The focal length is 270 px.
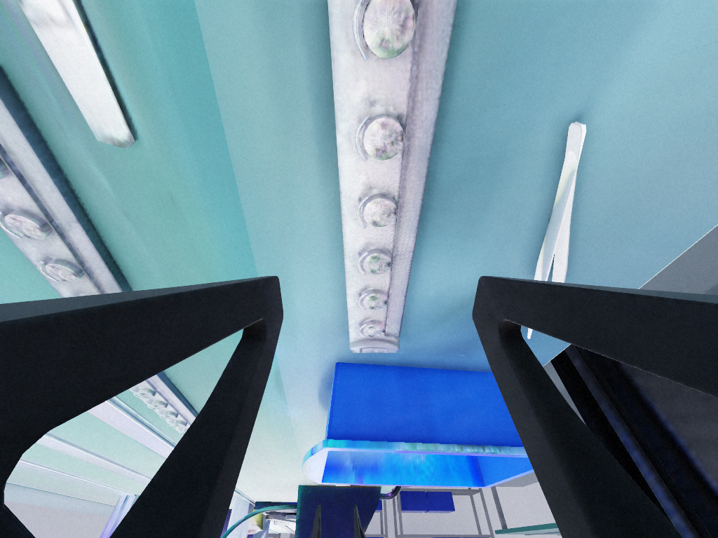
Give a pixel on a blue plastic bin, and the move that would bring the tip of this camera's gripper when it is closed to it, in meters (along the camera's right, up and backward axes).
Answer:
[367, 438], offset (0.000, -0.121, -0.123)

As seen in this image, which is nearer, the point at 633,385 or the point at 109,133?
the point at 109,133

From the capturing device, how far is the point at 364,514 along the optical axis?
0.679m

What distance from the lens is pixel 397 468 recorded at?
306mm

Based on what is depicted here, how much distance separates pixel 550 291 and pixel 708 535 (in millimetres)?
444

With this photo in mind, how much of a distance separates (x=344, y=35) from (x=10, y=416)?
0.109 metres

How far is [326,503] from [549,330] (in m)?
0.880

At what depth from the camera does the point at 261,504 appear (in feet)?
3.088

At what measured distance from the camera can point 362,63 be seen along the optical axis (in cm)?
8.9

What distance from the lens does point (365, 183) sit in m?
0.118

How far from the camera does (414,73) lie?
3.65 inches

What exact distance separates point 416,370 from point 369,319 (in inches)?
3.99

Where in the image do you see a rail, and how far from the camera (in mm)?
(52, 26), 88 mm

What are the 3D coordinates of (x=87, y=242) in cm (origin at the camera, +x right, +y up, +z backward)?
(-14.7, 1.4, -14.4)

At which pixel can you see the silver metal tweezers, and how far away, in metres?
(562, 230), 0.141 metres

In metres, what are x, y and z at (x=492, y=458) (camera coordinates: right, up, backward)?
(0.148, -0.210, -0.295)

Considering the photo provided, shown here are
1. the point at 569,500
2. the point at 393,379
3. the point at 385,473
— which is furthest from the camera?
the point at 385,473

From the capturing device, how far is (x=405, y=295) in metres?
0.173

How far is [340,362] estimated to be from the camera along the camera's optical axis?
0.248m

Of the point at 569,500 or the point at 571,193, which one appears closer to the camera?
the point at 569,500
